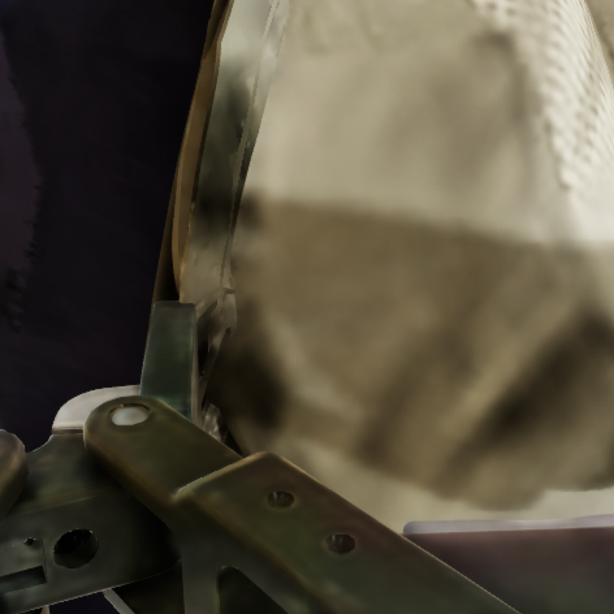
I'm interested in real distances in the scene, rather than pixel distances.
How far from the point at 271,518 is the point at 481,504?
6.2 cm

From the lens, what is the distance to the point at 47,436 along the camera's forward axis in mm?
222

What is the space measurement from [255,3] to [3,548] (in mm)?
90

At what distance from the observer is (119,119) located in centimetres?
19.5

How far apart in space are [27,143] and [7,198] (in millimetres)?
15

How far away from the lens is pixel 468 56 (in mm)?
140

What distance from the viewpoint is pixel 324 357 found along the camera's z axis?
6.00 inches

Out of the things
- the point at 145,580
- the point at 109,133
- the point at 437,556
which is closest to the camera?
the point at 437,556

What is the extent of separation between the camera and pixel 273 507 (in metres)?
0.090

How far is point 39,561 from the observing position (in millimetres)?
110

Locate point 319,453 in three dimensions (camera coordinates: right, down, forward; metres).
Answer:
(0.002, 0.025, 0.152)

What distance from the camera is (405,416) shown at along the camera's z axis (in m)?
0.146

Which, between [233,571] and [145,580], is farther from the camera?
[145,580]

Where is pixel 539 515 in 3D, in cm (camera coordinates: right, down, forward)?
(3.6, 3.2, 14.0)

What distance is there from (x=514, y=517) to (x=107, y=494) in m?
0.065

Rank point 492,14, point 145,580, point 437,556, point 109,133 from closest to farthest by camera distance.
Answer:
point 437,556 → point 145,580 → point 492,14 → point 109,133

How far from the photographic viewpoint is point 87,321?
21.6cm

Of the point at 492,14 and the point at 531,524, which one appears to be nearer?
the point at 531,524

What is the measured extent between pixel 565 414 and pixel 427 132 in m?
0.050

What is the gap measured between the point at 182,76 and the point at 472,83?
74mm

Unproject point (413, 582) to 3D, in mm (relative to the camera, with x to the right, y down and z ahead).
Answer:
(9, 24, 80)

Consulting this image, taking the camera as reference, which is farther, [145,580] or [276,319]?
[276,319]

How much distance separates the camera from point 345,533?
0.282ft
